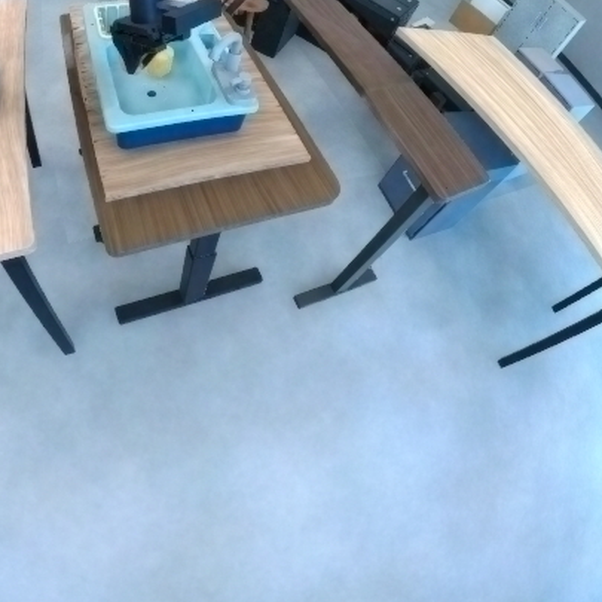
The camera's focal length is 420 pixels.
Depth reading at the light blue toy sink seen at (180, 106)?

671 millimetres

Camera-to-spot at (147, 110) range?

644 millimetres

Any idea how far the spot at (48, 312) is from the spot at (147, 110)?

494 millimetres

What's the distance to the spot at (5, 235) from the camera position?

526 millimetres

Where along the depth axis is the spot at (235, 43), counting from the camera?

599 millimetres

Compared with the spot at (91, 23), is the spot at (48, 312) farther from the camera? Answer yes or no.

yes

